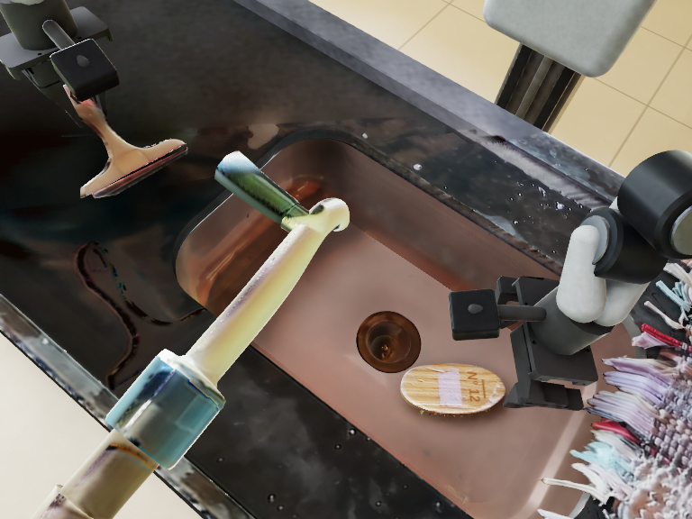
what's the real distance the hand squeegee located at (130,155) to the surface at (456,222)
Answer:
39.9 cm
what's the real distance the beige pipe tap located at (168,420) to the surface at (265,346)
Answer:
43.4 cm
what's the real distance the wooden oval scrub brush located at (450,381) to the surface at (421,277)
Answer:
15.7 cm
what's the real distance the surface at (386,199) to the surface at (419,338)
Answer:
19.8 cm
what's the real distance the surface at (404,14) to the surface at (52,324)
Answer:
194.3 cm
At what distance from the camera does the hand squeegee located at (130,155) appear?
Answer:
57.2 cm
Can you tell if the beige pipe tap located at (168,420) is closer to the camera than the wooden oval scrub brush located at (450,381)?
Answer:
yes
